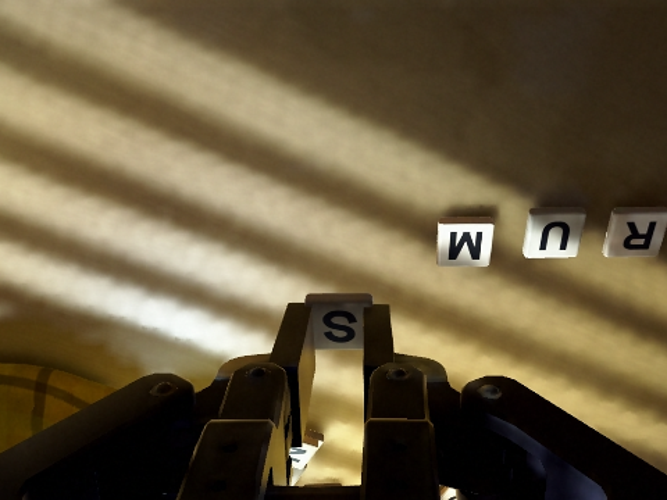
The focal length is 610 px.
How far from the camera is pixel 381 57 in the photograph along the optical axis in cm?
17.6

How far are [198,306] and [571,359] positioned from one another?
0.488ft

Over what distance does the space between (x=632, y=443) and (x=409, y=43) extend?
0.688 feet

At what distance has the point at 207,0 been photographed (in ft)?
0.556

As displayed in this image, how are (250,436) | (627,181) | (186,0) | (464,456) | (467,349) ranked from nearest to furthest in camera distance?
(250,436)
(464,456)
(186,0)
(627,181)
(467,349)

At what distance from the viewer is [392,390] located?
4.78 inches

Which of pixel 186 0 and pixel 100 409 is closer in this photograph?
pixel 100 409

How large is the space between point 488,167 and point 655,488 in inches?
4.72

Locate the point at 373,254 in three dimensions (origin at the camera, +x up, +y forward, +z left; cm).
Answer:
(-0.2, 21.6, -1.4)

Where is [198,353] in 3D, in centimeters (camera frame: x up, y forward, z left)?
(-4.1, 24.7, 5.4)

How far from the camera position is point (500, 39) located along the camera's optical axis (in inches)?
6.72

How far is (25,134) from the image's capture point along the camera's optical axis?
0.196m

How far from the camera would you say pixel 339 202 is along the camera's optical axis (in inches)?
8.03

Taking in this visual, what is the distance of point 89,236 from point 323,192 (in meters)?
0.083

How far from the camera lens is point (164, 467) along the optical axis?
0.414 feet

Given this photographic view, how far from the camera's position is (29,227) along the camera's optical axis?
21.6 centimetres

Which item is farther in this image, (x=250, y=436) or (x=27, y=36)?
(x=27, y=36)
